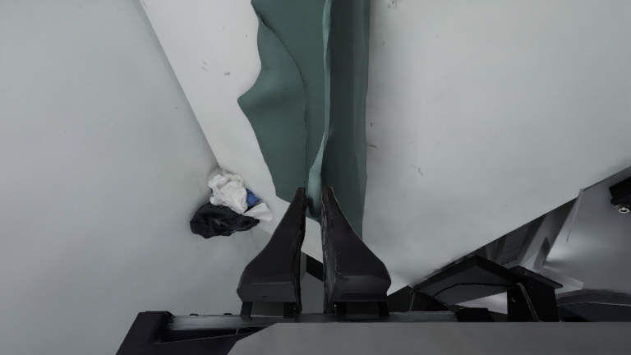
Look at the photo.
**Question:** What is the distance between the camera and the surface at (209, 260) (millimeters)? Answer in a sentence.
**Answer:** The distance from the camera to the surface at (209, 260) is 1039 millimeters.

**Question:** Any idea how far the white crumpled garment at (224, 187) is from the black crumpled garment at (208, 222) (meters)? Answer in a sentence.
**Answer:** The real-world distance between the white crumpled garment at (224, 187) and the black crumpled garment at (208, 222) is approximately 0.170 meters.

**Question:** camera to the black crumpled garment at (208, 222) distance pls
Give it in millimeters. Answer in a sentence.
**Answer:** The black crumpled garment at (208, 222) appears at a camera distance of 825 millimeters.

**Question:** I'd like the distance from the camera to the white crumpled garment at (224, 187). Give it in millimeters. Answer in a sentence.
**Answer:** From the lens, the white crumpled garment at (224, 187) is about 773 millimeters away.

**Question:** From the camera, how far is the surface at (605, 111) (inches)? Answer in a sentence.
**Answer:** The camera sees the surface at (605, 111) at a depth of 8.5 inches.

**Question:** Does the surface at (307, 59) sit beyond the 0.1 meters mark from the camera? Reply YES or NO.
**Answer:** YES.

